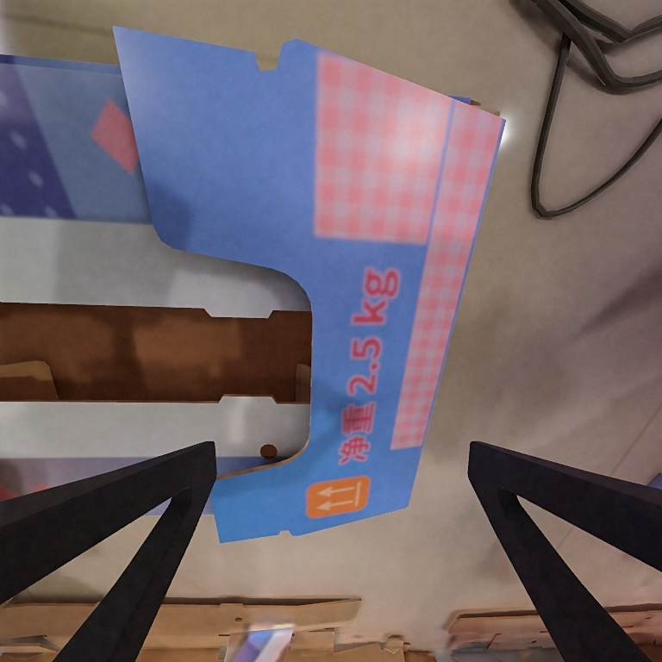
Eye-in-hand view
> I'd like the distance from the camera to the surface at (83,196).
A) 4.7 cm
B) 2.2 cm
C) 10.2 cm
C) 10.2 cm
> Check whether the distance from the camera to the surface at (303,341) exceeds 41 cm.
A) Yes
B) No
B) No
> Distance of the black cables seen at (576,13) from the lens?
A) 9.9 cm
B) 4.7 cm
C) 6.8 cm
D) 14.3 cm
D) 14.3 cm
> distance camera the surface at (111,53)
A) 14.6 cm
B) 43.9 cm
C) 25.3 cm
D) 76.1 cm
A) 14.6 cm
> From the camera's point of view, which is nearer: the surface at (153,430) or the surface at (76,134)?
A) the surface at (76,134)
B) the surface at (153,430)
A) the surface at (76,134)
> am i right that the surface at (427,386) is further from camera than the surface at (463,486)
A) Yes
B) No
B) No
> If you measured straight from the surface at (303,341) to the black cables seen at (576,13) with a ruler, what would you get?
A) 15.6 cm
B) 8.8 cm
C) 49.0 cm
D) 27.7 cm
D) 27.7 cm
